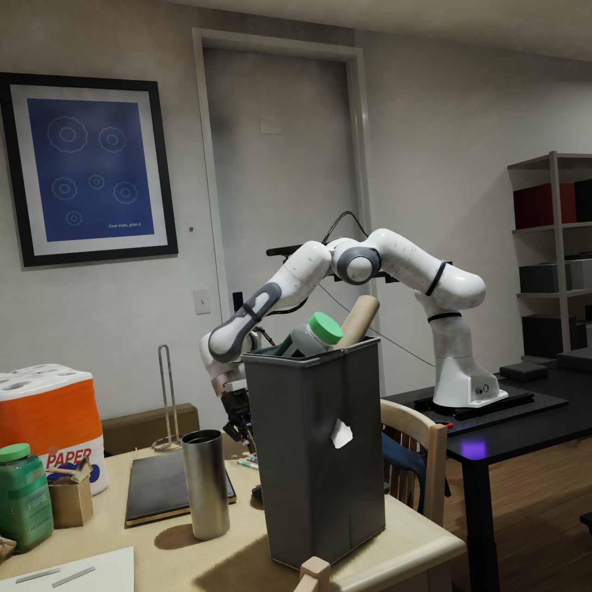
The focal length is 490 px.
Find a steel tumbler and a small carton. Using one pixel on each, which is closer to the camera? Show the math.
Steel tumbler: at (208, 472), depth: about 92.1 cm
Small carton: at (70, 513), depth: about 103.2 cm
Comparison: 92.1 < 103.2
Closer: steel tumbler
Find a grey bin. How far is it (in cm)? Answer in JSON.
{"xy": [309, 522], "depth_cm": 77.1}
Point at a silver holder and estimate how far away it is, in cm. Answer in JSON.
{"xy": [169, 436], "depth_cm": 147.8}
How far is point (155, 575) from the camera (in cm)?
83.3
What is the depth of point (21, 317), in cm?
200.0
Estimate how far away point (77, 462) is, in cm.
115.2
